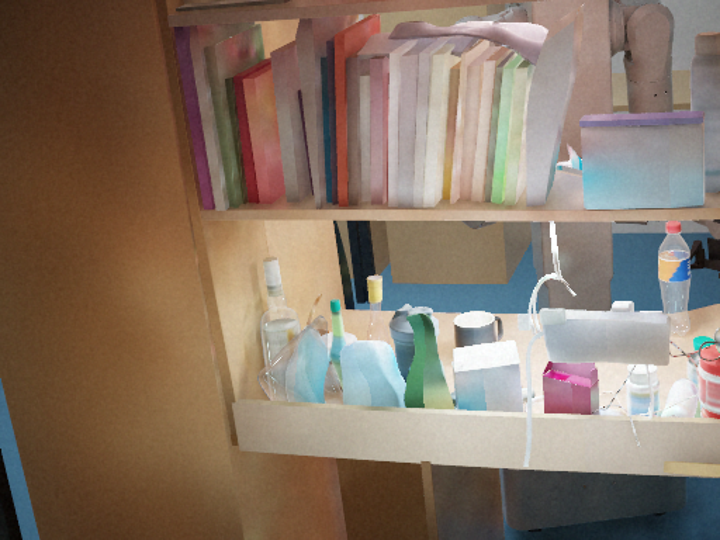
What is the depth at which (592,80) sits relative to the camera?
9.413 ft

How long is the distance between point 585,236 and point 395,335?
92.5 centimetres

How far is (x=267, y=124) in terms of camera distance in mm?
2197

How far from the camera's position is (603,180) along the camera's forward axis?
196.9cm

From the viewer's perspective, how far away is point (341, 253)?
9.940 ft

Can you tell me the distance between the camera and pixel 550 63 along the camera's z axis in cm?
194.4

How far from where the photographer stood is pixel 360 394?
2357 millimetres

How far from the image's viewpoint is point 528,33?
2.131 m

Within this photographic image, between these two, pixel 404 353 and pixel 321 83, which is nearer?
pixel 321 83

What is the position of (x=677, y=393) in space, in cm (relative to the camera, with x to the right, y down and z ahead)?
(59.9, 23.3, 224.8)

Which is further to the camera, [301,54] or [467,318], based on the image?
[467,318]

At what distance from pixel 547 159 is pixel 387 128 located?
29.5cm

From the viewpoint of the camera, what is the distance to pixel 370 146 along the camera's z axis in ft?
6.927

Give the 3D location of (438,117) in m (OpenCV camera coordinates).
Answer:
(0.134, -0.261, 2.036)

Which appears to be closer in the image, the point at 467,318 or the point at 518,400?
the point at 518,400

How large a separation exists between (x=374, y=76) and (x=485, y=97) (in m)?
0.196

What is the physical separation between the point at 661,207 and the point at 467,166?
1.144ft
